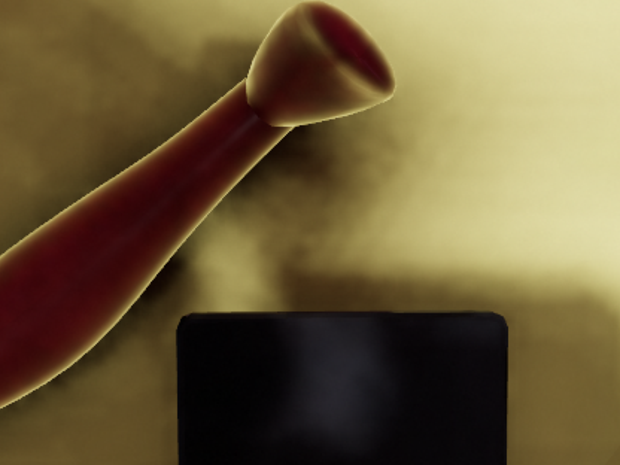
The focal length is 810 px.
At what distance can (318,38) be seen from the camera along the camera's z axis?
9.6cm

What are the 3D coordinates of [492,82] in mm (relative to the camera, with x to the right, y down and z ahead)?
(31, -26, 143)

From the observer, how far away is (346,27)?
3.67 inches

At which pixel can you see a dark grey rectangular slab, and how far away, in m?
(298, 437), 0.103 m

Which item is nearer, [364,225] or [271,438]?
[271,438]

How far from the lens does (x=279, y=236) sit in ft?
0.465

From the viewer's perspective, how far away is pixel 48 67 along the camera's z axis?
138 millimetres

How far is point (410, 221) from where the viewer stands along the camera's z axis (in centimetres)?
14.3

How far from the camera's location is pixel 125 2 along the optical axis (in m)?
0.138

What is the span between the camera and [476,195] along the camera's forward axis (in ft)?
0.472

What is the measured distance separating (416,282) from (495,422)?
0.139 ft

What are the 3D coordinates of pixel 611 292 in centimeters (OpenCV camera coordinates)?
(5.2, 1.1, 14.6)

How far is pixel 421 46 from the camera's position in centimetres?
14.2

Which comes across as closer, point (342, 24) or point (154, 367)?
point (342, 24)

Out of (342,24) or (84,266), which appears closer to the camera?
(342,24)

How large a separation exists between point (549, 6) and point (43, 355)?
102mm
